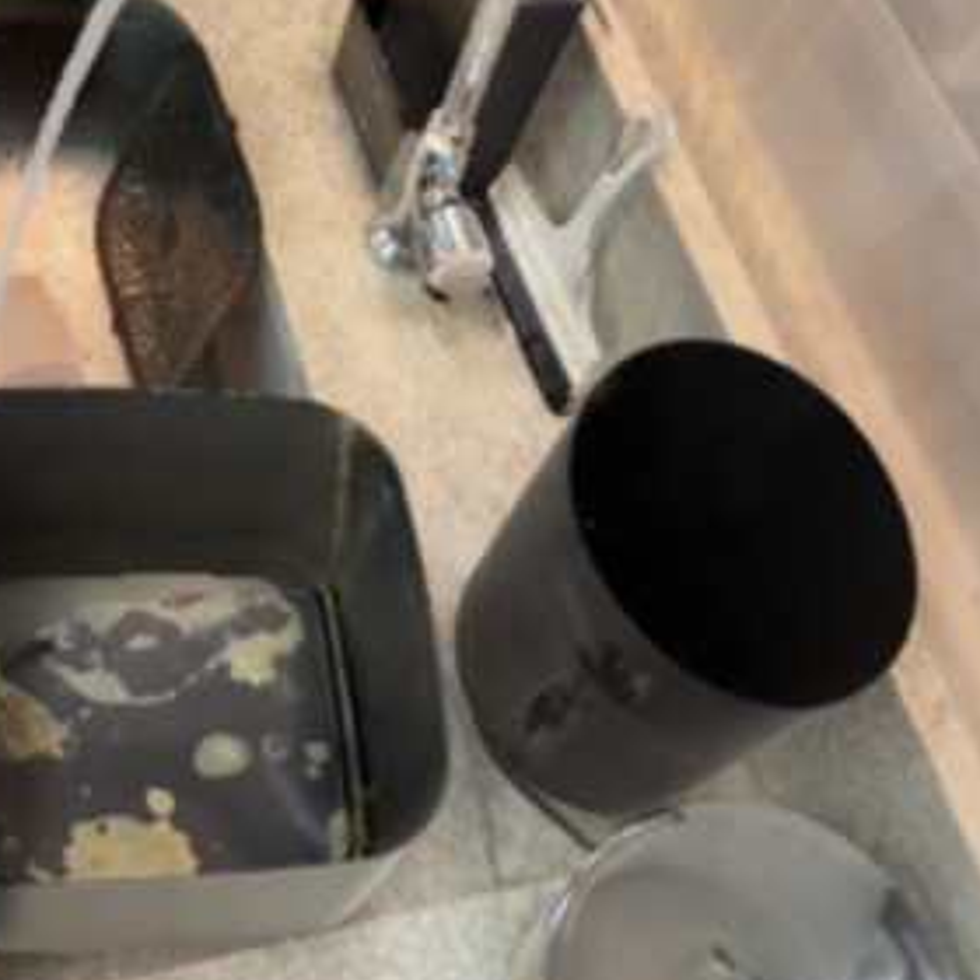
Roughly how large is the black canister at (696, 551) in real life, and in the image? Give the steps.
True size ≈ 19.9 cm
Opposite edges: (462, 685), (874, 450)
Size in the image = sqrt((874 - 462)^2 + (685 - 450)^2) = 474 px
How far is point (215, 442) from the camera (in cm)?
56.0
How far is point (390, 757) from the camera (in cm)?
55.4
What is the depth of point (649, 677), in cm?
47.8
